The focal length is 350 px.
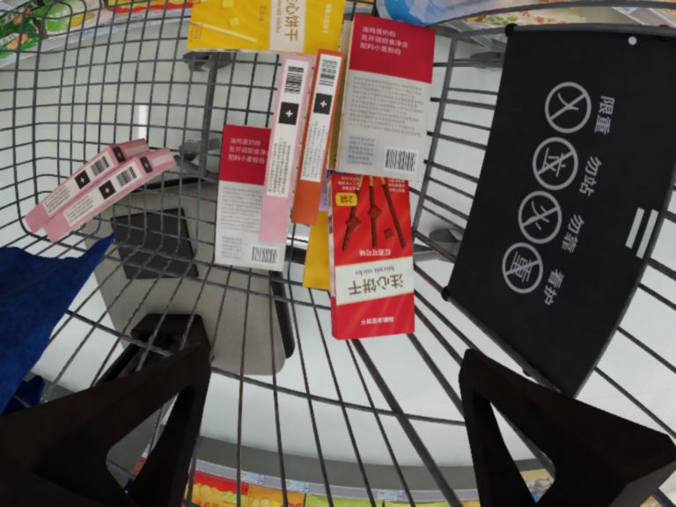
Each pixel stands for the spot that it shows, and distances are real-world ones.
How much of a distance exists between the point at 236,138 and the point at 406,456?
4.176 feet

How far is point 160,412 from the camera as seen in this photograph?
0.638ft

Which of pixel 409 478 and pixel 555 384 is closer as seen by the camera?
pixel 555 384

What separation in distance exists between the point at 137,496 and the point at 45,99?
1.23m

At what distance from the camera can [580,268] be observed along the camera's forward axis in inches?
6.97

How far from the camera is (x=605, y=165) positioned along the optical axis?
0.16m

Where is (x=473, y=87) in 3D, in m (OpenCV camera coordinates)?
(0.310, -0.378, 0.691)

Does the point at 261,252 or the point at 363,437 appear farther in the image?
the point at 363,437

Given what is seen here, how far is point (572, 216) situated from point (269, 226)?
0.752 ft

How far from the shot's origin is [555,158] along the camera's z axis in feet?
0.62

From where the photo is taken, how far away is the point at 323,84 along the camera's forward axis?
0.27 m

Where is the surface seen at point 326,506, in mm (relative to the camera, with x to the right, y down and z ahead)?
(-38, 863, 971)

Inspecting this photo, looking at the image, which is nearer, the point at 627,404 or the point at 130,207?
the point at 130,207

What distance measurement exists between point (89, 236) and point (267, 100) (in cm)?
52.8

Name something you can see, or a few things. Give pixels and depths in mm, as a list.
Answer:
- gray wire shopping cart (543, 251): 203 mm
- pink snack box (279, 212): 284 mm
- red white snack box (387, 129): 302 mm
- small pink box (99, 163): 272 mm
- orange snack box (308, 204): 307 mm

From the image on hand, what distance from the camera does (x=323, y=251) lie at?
1.271ft

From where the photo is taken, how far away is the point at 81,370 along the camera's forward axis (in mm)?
1157

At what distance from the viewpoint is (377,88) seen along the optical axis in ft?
0.96
